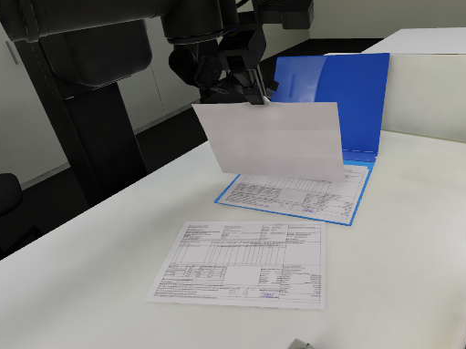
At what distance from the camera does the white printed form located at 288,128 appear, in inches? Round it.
28 inches.
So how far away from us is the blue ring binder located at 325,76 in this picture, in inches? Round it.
39 inches.
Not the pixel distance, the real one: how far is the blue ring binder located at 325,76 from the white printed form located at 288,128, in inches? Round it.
14 inches.
